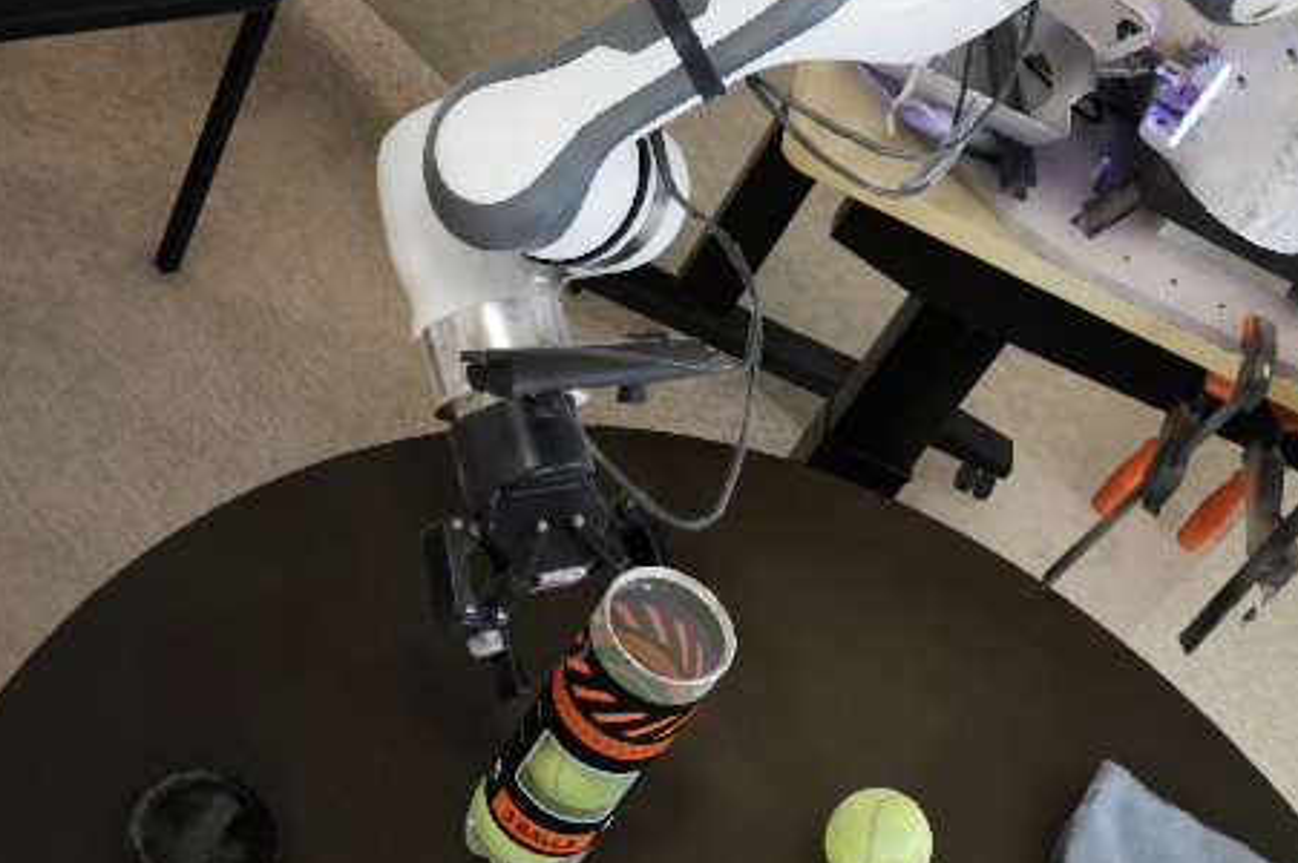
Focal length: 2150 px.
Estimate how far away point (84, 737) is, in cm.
116.6
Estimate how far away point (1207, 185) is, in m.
1.547
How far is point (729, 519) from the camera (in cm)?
153.1
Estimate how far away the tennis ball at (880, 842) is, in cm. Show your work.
Actual size ≈ 6.5 cm
Edges: (826, 842), (931, 842)
Size in pixels = 931 − 826 = 105 px
Distance from the camera = focal length × actual size / size in pixels = 2150 × 6.5 / 105 = 133.1 cm
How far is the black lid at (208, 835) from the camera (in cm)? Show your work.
Actual size ≈ 8.1 cm
Edges: (126, 835), (279, 835)
Size in pixels = 279 − 126 = 153 px
Distance from the camera = focal length × actual size / size in pixels = 2150 × 8.1 / 153 = 113.8 cm
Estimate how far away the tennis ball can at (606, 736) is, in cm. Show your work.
Actual size ≈ 7.4 cm
Edges: (541, 687), (650, 770)
Size in pixels = √((650 − 541)² + (770 − 687)²) = 137 px
Distance from the camera = focal length × actual size / size in pixels = 2150 × 7.4 / 137 = 116.1 cm
